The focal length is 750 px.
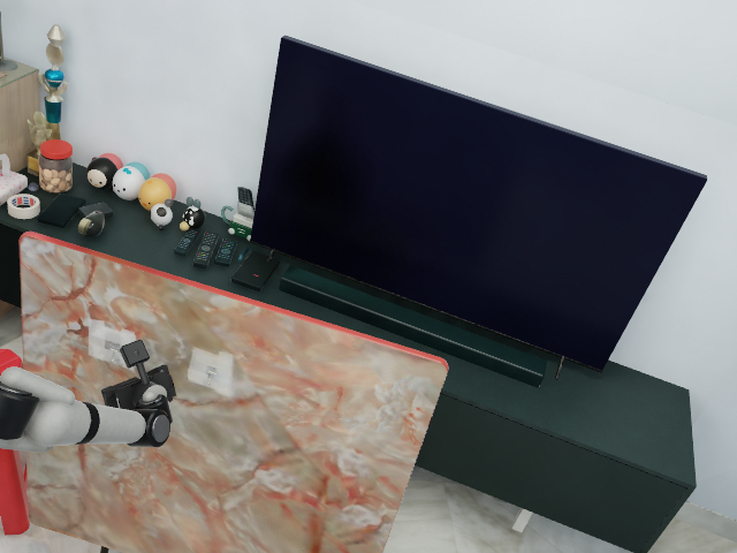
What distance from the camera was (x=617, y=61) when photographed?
2037 mm

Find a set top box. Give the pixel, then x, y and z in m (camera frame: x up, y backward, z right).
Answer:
[253,277], at (-0.002, -2.428, -0.370)

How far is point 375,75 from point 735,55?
94.1 cm

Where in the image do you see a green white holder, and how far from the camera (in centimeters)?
(244, 207), 257.8 centimeters

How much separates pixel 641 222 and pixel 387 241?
2.490 ft

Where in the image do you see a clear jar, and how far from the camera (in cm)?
(57, 169), 253.6 cm

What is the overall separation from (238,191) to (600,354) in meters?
1.305

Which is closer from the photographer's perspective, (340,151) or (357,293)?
(340,151)

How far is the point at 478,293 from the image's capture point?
7.817 feet

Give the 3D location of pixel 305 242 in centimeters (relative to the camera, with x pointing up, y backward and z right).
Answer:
(11.2, -248.1, -20.7)

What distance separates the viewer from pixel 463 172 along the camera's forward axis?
218.3cm

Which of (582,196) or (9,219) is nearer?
(582,196)

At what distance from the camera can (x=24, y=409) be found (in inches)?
40.99

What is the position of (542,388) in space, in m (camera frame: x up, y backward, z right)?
(-0.348, -2.334, 0.541)

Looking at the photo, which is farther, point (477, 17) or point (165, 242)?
point (165, 242)

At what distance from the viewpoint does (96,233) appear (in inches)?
95.71

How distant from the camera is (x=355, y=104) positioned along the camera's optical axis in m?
2.174

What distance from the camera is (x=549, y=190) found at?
2133mm

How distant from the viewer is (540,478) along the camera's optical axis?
2.301 m

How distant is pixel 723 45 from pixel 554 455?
122.1 centimetres

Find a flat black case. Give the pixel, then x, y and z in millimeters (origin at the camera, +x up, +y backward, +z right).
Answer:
[53, 212], at (210, -2469, -1033)
